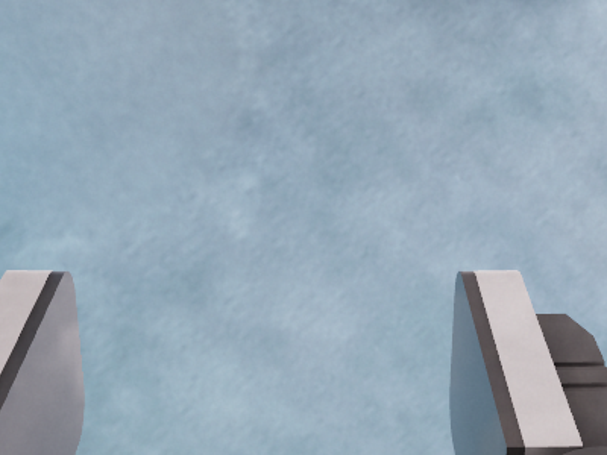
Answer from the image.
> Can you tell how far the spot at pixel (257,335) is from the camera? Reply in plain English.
The spot at pixel (257,335) sits 29.6 centimetres from the camera.
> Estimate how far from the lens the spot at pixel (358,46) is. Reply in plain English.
The depth of the spot at pixel (358,46) is 30.5 centimetres.
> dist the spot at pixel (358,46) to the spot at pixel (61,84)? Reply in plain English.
The distance separating the spot at pixel (358,46) and the spot at pixel (61,84) is roughly 7.4 centimetres.
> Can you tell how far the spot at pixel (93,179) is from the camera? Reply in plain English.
The range from the camera to the spot at pixel (93,179) is 28.8 centimetres.
